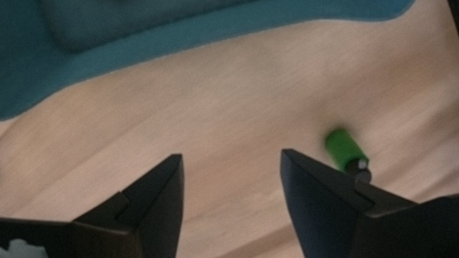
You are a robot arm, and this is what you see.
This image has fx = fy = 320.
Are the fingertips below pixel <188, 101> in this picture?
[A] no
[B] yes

B

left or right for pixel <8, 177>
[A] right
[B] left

B

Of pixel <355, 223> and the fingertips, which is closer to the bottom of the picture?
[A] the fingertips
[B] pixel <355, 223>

B

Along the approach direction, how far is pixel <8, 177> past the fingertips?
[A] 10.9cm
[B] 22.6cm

A

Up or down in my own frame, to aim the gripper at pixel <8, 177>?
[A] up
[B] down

B

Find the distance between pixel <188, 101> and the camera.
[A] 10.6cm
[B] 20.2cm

B

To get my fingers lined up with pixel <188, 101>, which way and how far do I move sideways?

2.0cm left.

